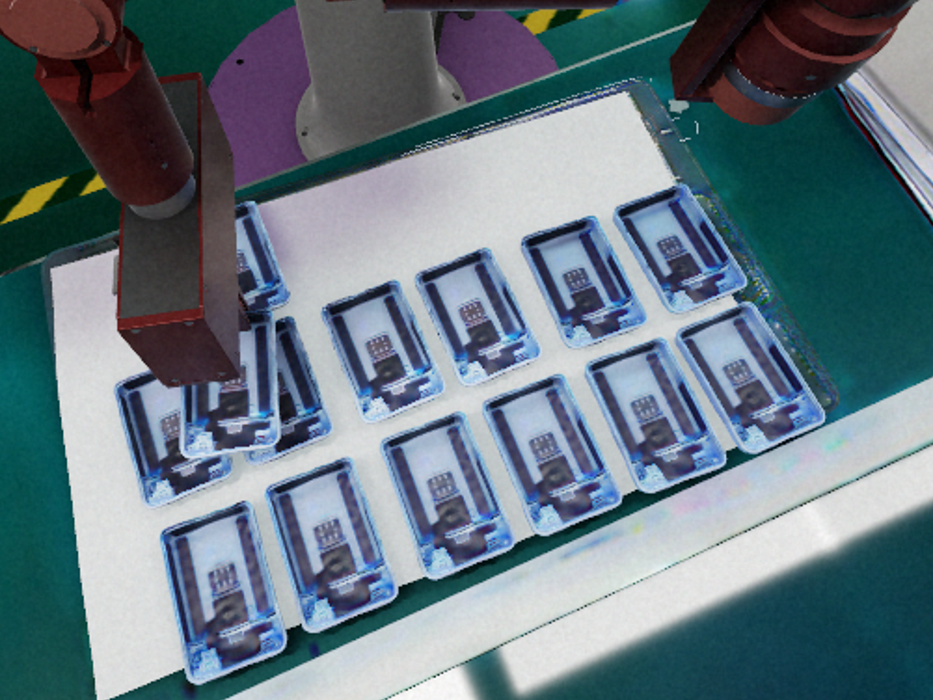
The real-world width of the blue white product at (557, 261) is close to 6.7 centimeters.
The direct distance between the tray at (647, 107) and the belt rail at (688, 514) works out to 34.5 centimeters.
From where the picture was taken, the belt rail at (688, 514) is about 60.3 centimeters away.
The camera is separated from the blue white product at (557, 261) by 69.7 centimeters.
